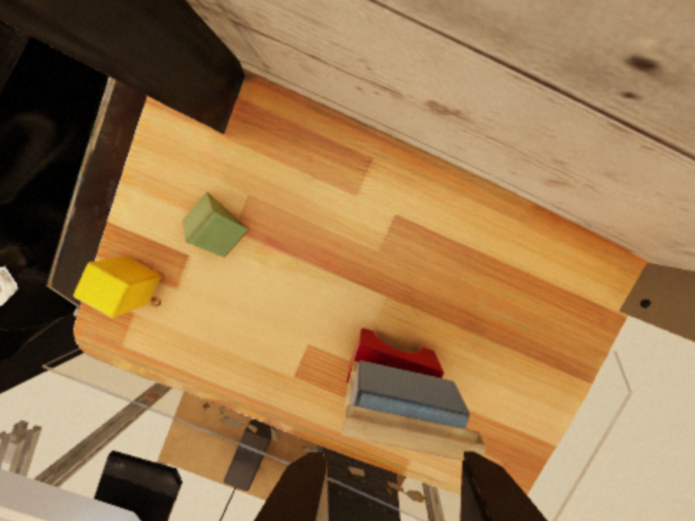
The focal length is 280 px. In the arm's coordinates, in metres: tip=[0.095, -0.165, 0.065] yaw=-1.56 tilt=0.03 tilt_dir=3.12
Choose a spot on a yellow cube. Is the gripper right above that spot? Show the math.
Yellow cube: at (134, 283)
Spot straight below the gripper: (381, 321)
Offset right in the picture ≈ -0.167 m
Offset up in the picture ≈ 0.037 m
Picture right, in the arm's axes = (cos(yaw), sin(yaw)) = (cos(-1.56), sin(-1.56)) = (0.011, -1.000)
Picture up, in the arm's axes = (-sin(yaw), cos(yaw)) = (1.000, 0.011)
Move = offset right × picture right + offset up × picture up = -0.167 × (0.011, -1.000) + 0.037 × (1.000, 0.011) = (0.035, 0.167) m
Goal = tip + move = (0.095, -0.165) + (0.035, 0.167) = (0.130, 0.002) m
Distance to move = √(0.035² + 0.167²) = 0.171 m
Lined up (within 0.02 m)? 0.171 ≥ 0.02, so no
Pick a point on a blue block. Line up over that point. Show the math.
Blue block: at (440, 409)
Spot straight below the gripper: (381, 321)
Offset right in the picture ≈ 0.028 m
Offset up in the picture ≈ -0.015 m
Picture right, in the arm's axes = (cos(yaw), sin(yaw)) = (cos(-1.56), sin(-1.56)) = (0.011, -1.000)
Picture up, in the arm's axes = (-sin(yaw), cos(yaw)) = (1.000, 0.011)
Move = offset right × picture right + offset up × picture up = 0.028 × (0.011, -1.000) + (-0.015) × (1.000, 0.011) = (-0.015, -0.028) m
Goal = tip + move = (0.095, -0.165) + (-0.015, -0.028) = (0.080, -0.193) m
Distance to move = √((-0.015)² + (-0.028)²) = 0.032 m
Lined up to begin with (within 0.02 m)? 0.032 ≥ 0.02, so no
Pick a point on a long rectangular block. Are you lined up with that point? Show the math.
Long rectangular block: at (382, 432)
Spot straight below the gripper: (381, 321)
Offset right in the picture ≈ -0.002 m
Offset up in the picture ≈ -0.020 m
Picture right, in the arm's axes = (cos(yaw), sin(yaw)) = (cos(-1.56), sin(-1.56)) = (0.011, -1.000)
Picture up, in the arm's axes = (-sin(yaw), cos(yaw)) = (1.000, 0.011)
Move = offset right × picture right + offset up × picture up = -0.002 × (0.011, -1.000) + (-0.020) × (1.000, 0.011) = (-0.020, 0.002) m
Goal = tip + move = (0.095, -0.165) + (-0.020, 0.002) = (0.075, -0.163) m
Distance to move = √((-0.020)² + 0.002²) = 0.02010 m
Lined up (within 0.02 m)? 0.02010 ≥ 0.02, so no
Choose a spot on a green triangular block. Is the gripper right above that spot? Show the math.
Green triangular block: at (223, 236)
Spot straight below the gripper: (381, 321)
Offset right in the picture ≈ -0.113 m
Offset up in the picture ≈ 0.067 m
Picture right, in the arm's axes = (cos(yaw), sin(yaw)) = (cos(-1.56), sin(-1.56)) = (0.011, -1.000)
Picture up, in the arm's axes = (-sin(yaw), cos(yaw)) = (1.000, 0.011)
Move = offset right × picture right + offset up × picture up = -0.113 × (0.011, -1.000) + 0.067 × (1.000, 0.011) = (0.066, 0.114) m
Goal = tip + move = (0.095, -0.165) + (0.066, 0.114) = (0.161, -0.051) m
Distance to move = √(0.066² + 0.114²) = 0.132 m
Lined up (within 0.02 m)? 0.132 ≥ 0.02, so no
